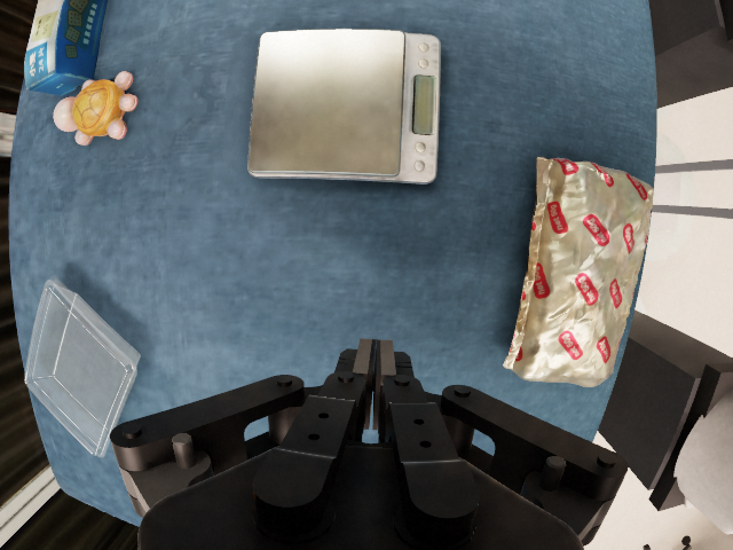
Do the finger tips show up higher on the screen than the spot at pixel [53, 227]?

No.

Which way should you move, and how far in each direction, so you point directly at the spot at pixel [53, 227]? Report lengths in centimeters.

Left: 29.5 cm; up: 6.1 cm.

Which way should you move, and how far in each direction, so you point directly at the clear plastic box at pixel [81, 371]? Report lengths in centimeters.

Left: 24.7 cm; down: 6.0 cm.

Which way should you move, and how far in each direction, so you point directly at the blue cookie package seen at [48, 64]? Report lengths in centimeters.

Left: 25.7 cm; up: 19.4 cm.

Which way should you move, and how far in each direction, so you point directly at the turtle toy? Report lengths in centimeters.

Left: 21.4 cm; up: 14.7 cm.

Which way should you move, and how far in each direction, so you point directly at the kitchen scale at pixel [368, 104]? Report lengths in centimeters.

Left: 0.6 cm; up: 12.9 cm.

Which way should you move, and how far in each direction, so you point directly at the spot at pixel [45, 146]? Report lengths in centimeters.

Left: 30.8 cm; up: 13.8 cm.

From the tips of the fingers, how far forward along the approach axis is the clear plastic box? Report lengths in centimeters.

~7.4 cm.

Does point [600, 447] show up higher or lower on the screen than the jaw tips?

Lower.

